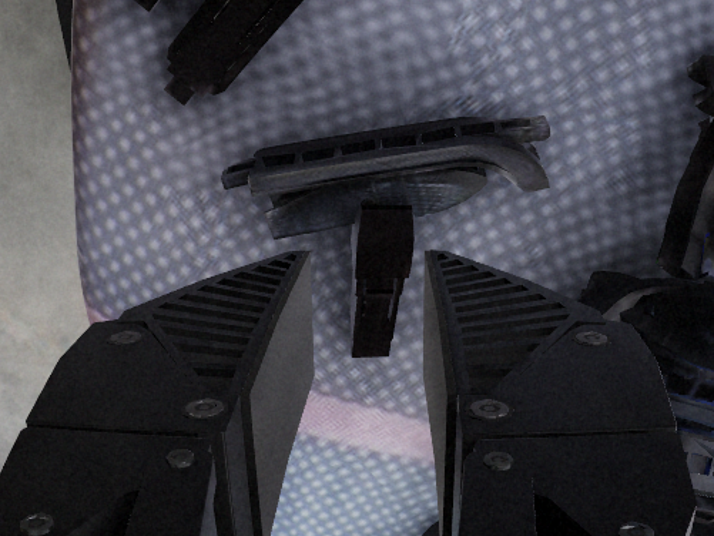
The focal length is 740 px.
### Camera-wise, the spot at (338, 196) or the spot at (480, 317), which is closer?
It's the spot at (480, 317).

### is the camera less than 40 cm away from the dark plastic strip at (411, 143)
yep

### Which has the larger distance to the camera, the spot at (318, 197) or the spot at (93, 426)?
I'd go with the spot at (318, 197).

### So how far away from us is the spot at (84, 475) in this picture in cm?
The depth is 6.7 cm.

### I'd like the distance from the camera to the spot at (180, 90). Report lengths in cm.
I'd say 16.9 cm.

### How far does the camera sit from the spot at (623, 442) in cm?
Roughly 7.2 cm from the viewpoint.

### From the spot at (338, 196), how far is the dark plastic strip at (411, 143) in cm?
About 2.1 cm, straight-line.

